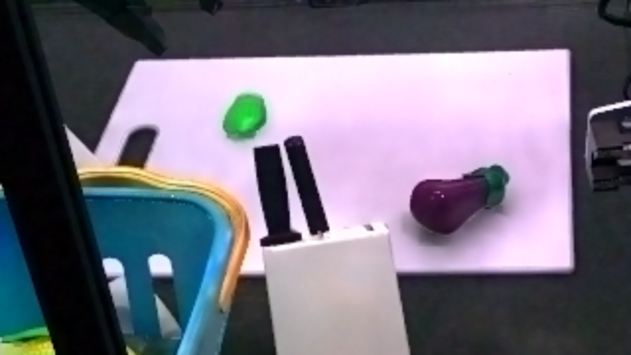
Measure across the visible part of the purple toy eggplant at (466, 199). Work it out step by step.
Actual size ~ 7.0 cm
Opposite edges: (411, 212), (506, 191)
Apparent size = sqrt((506 - 411)**2 + (212 - 191)**2) = 97 px
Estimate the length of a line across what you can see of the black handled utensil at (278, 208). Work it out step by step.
Actual size ~ 5.6 cm
Opposite edges: (273, 144), (281, 244)
Apparent size = sqrt((281 - 273)**2 + (244 - 144)**2) = 100 px
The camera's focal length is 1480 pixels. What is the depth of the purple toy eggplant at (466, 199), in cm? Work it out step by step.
Distance = focal length * actual size / apparent size = 1480 * 7.0 / 97 = 106.8 cm
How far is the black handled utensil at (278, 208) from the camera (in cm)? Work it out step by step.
Distance = focal length * actual size / apparent size = 1480 * 5.6 / 100 = 82.9 cm
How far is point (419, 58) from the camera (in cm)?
120.7
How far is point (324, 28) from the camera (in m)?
1.26
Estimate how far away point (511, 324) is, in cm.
95.8
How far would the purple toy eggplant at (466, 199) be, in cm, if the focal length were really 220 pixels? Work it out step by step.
Distance = focal length * actual size / apparent size = 220 * 7.0 / 97 = 15.9 cm
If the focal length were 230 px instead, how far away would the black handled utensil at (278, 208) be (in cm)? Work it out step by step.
Distance = focal length * actual size / apparent size = 230 * 5.6 / 100 = 12.9 cm
